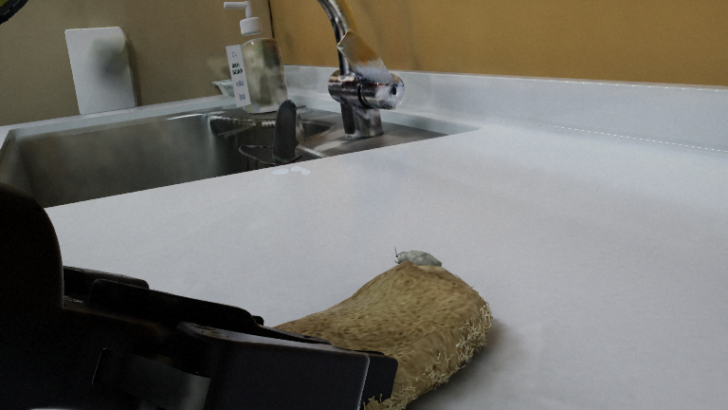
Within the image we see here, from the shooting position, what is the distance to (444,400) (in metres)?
0.265

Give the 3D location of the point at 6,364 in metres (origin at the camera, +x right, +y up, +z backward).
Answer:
(-0.075, -0.034, -0.160)

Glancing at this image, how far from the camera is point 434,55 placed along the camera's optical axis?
1017 millimetres

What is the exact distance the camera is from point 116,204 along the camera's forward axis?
2.135 feet

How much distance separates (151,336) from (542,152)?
20.97 inches

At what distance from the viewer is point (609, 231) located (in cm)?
43.0

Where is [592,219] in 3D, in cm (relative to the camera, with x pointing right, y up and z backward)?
(13.6, -0.9, -45.4)

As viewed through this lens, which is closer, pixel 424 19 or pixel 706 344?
pixel 706 344

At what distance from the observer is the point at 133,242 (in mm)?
521

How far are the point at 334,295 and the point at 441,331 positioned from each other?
0.107 metres

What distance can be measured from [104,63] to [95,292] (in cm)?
144.1

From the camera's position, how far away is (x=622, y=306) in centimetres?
32.7

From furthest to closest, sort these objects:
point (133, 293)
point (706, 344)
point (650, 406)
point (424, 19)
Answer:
point (424, 19) → point (706, 344) → point (650, 406) → point (133, 293)

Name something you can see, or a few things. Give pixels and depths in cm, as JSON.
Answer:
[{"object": "soap bottle", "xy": [264, 73], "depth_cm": 135.2}, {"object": "chrome faucet", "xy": [365, 99], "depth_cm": 90.9}]

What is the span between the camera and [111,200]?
26.33 inches

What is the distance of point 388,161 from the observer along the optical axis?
0.701 metres

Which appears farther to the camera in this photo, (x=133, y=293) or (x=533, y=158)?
(x=533, y=158)

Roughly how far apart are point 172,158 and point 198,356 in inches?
55.49
